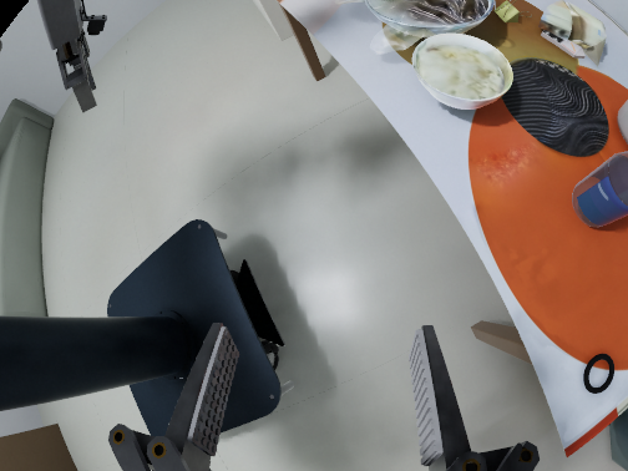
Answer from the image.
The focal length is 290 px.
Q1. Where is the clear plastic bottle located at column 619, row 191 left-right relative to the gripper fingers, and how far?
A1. Something like 9.8 in to the right.

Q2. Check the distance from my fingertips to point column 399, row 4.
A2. That's about 15.1 in.

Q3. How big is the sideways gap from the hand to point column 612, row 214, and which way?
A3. 10.5 in to the right.

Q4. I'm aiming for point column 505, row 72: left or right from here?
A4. I'm going with right.

